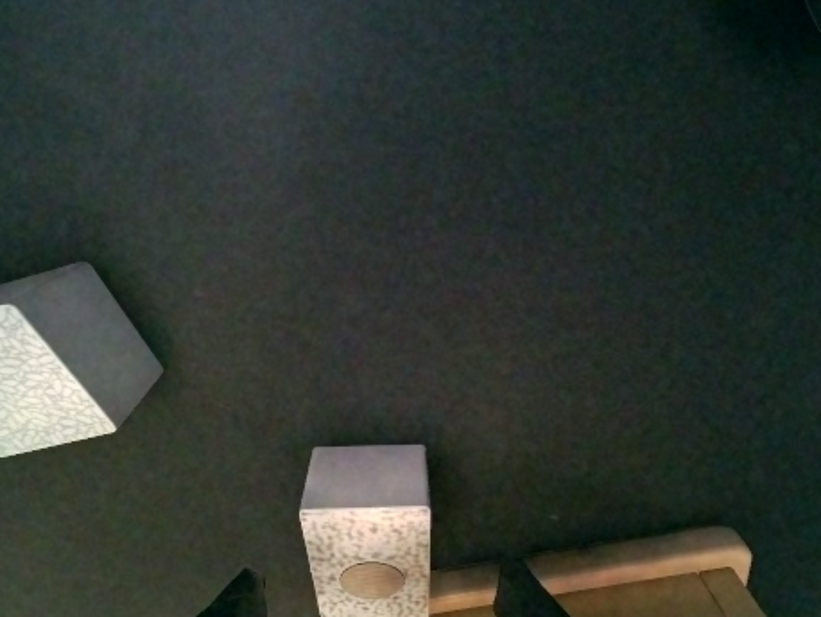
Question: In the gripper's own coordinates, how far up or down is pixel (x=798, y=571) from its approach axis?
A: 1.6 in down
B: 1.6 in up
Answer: A

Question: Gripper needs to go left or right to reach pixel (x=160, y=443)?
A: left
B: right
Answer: A

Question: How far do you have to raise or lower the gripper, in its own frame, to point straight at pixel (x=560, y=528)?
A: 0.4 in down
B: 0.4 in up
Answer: A

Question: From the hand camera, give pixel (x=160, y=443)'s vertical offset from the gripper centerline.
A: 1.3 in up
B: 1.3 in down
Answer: A

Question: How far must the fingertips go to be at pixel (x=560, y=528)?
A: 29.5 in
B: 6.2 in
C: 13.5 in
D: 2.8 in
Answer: D

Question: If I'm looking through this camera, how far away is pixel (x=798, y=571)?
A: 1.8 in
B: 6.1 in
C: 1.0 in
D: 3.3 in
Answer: B

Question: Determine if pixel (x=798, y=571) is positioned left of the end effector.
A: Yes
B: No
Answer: B

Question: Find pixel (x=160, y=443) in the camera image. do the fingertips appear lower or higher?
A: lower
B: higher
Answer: A

